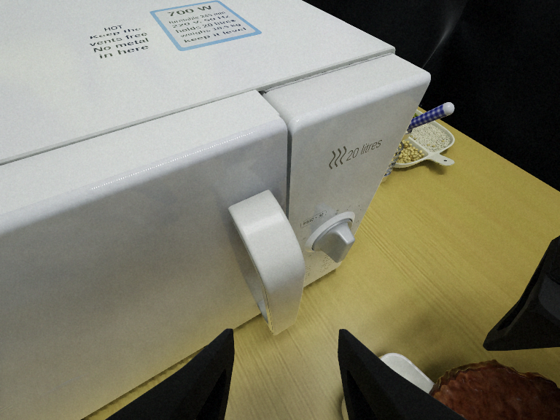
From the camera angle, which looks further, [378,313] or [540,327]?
[378,313]

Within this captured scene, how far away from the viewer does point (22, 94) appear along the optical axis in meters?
0.10

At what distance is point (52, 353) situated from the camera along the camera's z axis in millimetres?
121

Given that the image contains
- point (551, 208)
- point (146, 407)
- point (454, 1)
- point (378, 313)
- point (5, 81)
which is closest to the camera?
point (146, 407)

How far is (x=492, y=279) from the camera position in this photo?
31.4cm

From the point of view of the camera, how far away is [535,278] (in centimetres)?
14.5

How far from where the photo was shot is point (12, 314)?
90 mm

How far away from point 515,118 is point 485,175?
0.53 m

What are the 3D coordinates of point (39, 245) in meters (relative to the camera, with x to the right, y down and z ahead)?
(-0.075, 0.011, 0.076)

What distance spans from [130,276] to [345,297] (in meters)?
0.26

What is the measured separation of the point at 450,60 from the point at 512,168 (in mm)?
603

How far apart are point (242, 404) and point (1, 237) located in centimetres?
25.6

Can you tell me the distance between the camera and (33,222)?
7.0 cm

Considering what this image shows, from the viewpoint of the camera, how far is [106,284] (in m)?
0.10

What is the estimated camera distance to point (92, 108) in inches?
3.75

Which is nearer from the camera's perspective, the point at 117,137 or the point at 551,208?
the point at 117,137

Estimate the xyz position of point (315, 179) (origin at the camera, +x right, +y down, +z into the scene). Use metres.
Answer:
(0.019, -0.016, 0.130)
